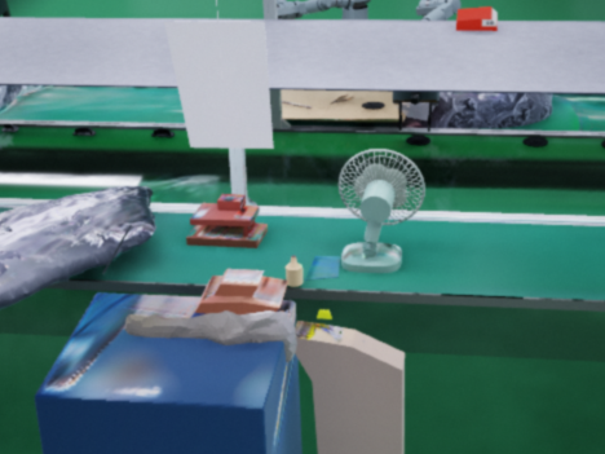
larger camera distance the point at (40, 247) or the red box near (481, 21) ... The red box near (481, 21).
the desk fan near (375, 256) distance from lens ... 3.37 meters.
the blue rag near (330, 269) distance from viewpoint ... 3.38 meters.
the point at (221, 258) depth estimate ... 3.47 meters.
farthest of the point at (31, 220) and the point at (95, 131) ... The point at (95, 131).
